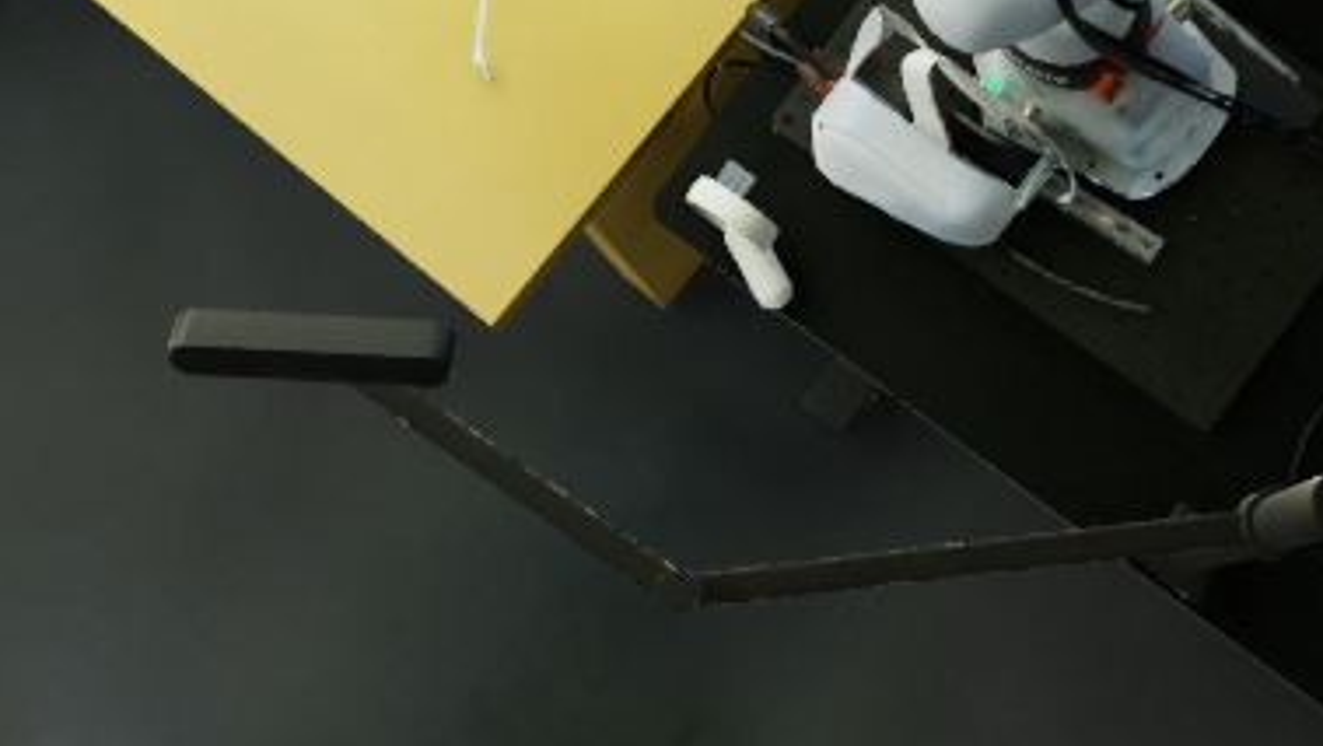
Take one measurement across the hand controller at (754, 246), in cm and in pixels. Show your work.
Real size ≈ 12.6 cm
Edges: (706, 178), (790, 296)
Apparent size = √((790 - 706)² + (296 - 178)²) = 145 px
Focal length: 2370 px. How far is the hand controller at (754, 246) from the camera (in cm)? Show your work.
Depth = focal length × real size / apparent size = 2370 × 12.6 / 145 = 205.9 cm
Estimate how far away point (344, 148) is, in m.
2.131
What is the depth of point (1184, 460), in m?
1.995
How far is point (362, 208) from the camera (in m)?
2.123
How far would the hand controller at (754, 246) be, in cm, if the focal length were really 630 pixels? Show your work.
Depth = focal length × real size / apparent size = 630 × 12.6 / 145 = 54.7 cm
